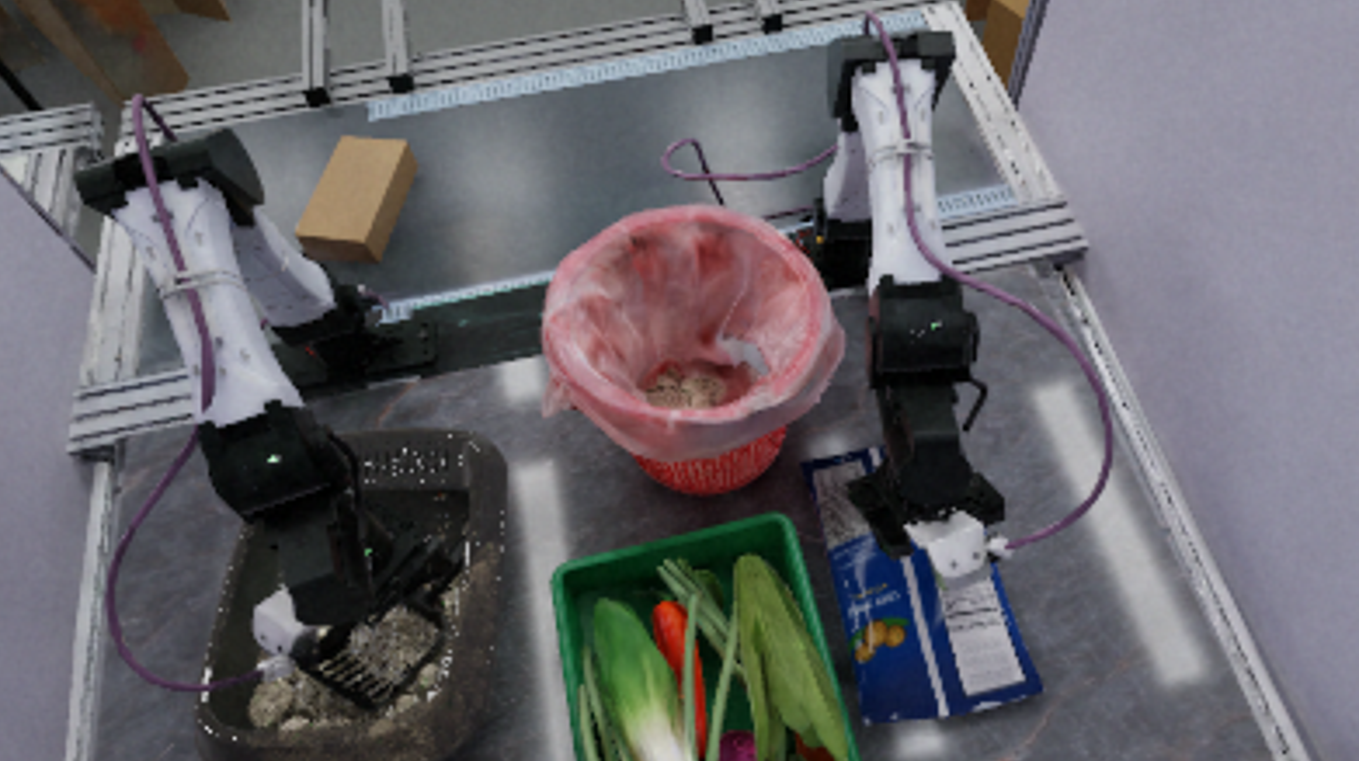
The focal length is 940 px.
Find the depth of the green long beans @ (703, 602). I need it in centimetres. Round it. Return JSON.

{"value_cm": 92}

Edge to edge, how wide is the translucent pinkish trash bag @ (714, 290), in centimetres? Round it. Return JSON.

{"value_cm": 28}

In this picture, how far from the camera is the long green vegetable @ (780, 679), in centimetres? Round it. Return JSON.

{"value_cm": 83}

Please estimate how far the green long beans @ (703, 602) lies from the long green vegetable @ (780, 679). I need it in centimetres. Round it. Return JSON.

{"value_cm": 13}

